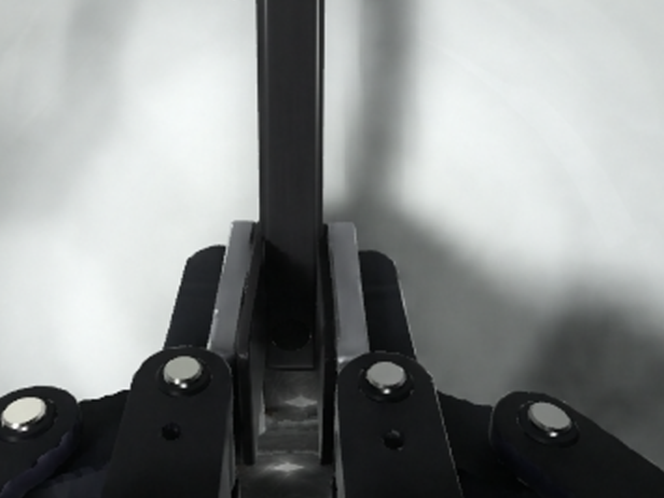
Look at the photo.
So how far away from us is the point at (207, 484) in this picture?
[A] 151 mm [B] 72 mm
[B] 72 mm
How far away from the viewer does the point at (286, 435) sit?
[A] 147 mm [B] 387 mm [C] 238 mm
[A] 147 mm
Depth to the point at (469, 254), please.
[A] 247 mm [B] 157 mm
[B] 157 mm
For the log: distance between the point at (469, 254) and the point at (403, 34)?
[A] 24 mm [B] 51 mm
[B] 51 mm
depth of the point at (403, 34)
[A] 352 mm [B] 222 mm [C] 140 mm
[C] 140 mm
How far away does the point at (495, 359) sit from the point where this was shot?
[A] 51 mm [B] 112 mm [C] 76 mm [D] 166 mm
[D] 166 mm
